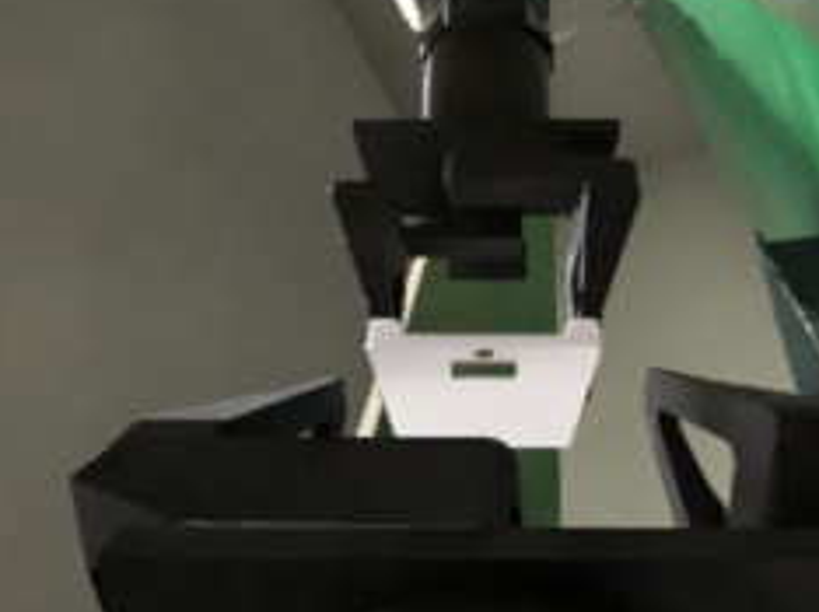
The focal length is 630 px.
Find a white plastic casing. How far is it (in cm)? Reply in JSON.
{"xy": [456, 403], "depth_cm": 21.1}
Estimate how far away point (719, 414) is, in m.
0.131
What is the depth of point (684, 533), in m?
0.084
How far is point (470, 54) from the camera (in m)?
0.261
